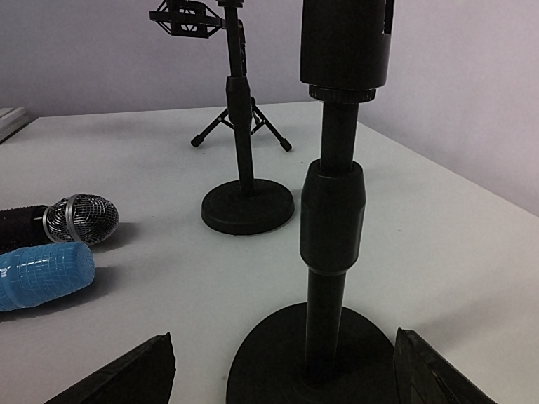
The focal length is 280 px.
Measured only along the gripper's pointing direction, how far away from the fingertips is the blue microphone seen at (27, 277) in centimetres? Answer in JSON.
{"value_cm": 10.8}
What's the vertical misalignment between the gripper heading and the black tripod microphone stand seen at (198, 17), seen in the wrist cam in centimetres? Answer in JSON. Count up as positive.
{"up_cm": 17.3}
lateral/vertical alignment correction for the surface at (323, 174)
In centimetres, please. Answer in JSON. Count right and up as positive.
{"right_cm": 1.2, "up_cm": 4.7}
